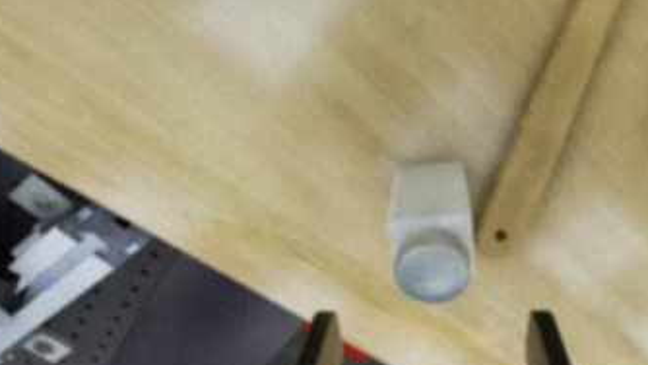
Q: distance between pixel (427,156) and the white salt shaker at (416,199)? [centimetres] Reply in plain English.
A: Straight-line distance, pixel (427,156) to the white salt shaker at (416,199): 3.8 cm.
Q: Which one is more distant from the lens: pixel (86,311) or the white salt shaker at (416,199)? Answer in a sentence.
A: Comparing pixel (86,311) with the white salt shaker at (416,199), the object at greater depth is pixel (86,311).
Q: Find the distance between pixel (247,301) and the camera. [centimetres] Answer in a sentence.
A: Relative to the camera, pixel (247,301) sits at a depth of 39.2 cm.
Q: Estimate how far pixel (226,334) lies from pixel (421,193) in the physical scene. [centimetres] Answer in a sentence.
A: The Euclidean distance from pixel (421,193) to pixel (226,334) measures 33.4 cm.
